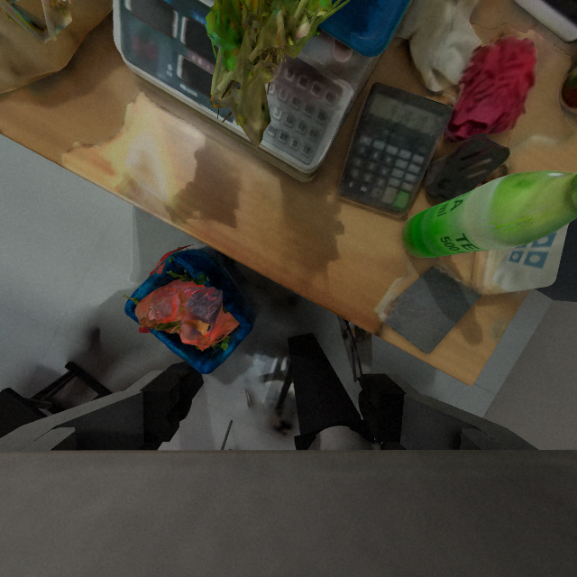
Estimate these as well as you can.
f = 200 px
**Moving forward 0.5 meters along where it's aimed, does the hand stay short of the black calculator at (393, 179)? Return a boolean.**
False

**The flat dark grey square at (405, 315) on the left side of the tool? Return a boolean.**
False

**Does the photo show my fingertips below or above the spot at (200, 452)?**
Above

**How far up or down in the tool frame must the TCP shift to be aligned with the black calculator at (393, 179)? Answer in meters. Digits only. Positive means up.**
0.195

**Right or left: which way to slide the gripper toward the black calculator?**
right

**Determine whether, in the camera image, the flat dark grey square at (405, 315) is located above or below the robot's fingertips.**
Above

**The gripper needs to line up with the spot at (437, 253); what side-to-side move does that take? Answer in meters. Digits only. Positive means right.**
0.232

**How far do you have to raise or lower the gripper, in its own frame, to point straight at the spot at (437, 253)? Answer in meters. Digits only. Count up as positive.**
0.077

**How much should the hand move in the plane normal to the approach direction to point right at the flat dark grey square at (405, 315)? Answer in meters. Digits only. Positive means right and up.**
0.217, -0.023

